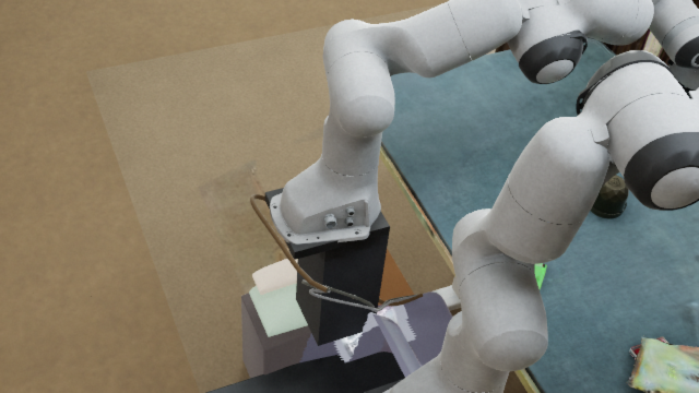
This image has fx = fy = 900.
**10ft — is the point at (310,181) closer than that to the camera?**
Yes

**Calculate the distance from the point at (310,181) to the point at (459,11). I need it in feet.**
Approx. 1.5ft

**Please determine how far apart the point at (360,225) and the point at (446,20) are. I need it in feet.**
Approx. 1.5ft

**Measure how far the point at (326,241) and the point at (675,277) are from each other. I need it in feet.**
Approx. 2.3ft

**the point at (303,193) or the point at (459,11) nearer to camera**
The point at (459,11)

